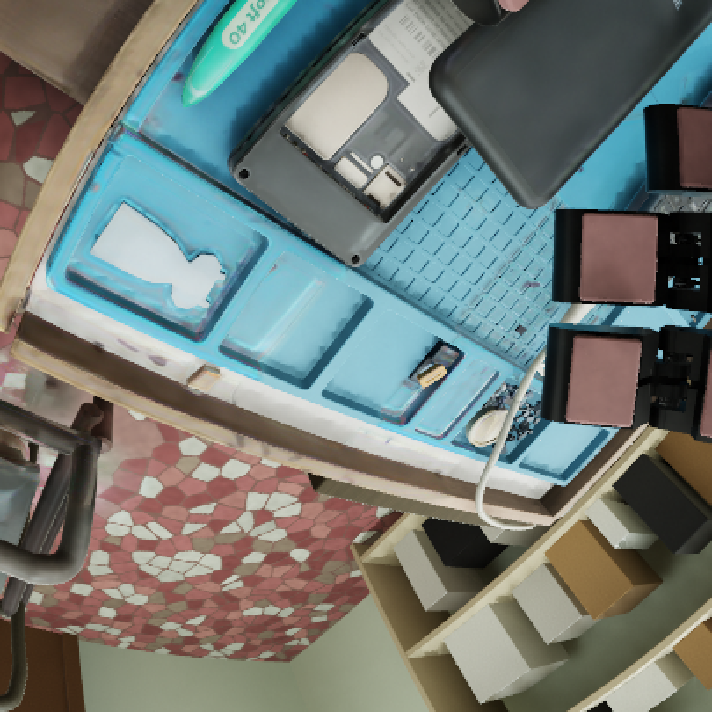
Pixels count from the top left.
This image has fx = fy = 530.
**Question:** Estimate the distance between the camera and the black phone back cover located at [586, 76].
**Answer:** Somewhere near 11.4 cm.

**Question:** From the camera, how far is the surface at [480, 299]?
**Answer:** It's 20.0 cm away.

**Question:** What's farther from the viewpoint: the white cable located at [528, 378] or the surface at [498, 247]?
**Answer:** I'd go with the white cable located at [528, 378].

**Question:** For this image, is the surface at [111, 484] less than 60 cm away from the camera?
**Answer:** No

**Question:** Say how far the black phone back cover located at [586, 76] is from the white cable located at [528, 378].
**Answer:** Best guess: 13.3 cm.

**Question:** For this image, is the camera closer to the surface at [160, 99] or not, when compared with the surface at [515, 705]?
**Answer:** Yes

